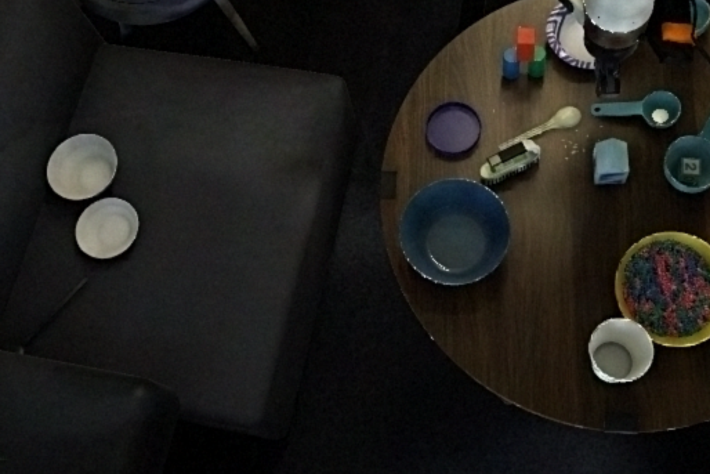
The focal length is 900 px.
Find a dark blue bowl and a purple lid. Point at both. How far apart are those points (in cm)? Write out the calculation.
Dark blue bowl: at (455, 235), depth ~ 146.6 cm
Purple lid: at (452, 138), depth ~ 152.5 cm
Gap in the image plane ~ 16.0 cm
Depth gap = 152.5 - 146.6 = 5.9 cm
Straight-line distance = sqrt(gap in the image plane**2 + depth gap**2) = sqrt(16.0**2 + 5.9**2) = 17.1 cm
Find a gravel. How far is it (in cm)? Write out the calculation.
Location: (687, 293)
Edges: (669, 239), (669, 335)
Span in pixels = 335 - 239 = 96 px
Physical span ~ 14.6 cm
Depth = focal length * physical span / span in pixels = 900 * 14.6 / 96 = 136.9 cm
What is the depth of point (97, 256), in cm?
219.7
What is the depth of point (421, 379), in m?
2.46
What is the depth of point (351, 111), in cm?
249.4
